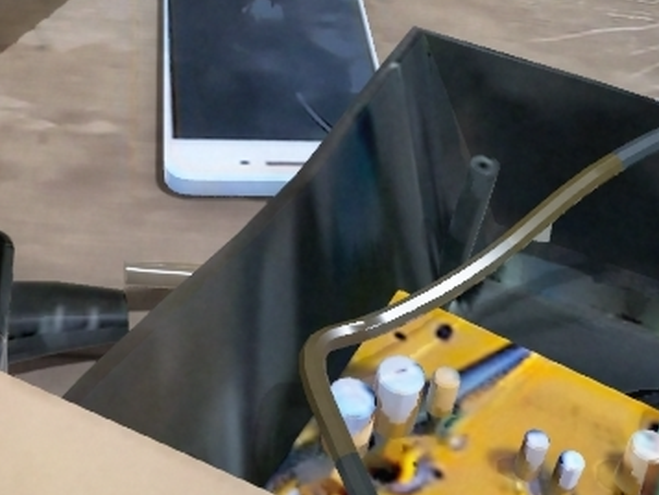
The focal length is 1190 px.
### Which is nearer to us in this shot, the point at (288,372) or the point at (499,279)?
The point at (288,372)

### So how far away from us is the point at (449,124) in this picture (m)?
0.314m

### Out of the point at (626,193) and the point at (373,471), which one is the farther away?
The point at (626,193)

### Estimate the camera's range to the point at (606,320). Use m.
0.314m

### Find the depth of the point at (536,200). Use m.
0.326m

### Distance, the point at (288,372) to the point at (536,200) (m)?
0.108m

